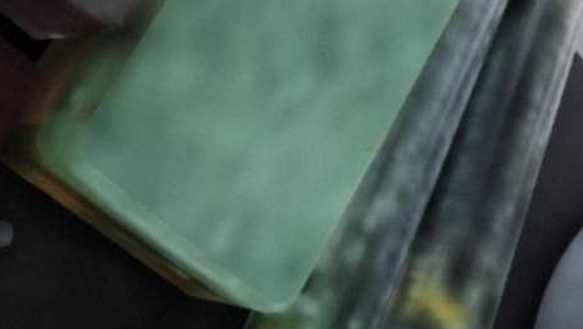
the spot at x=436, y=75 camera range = 35.5 centimeters
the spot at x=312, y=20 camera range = 31.3 centimeters
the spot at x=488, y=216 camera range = 36.7 centimeters
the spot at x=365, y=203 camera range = 33.5 centimeters
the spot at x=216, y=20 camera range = 29.2 centimeters
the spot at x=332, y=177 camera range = 32.1 centimeters
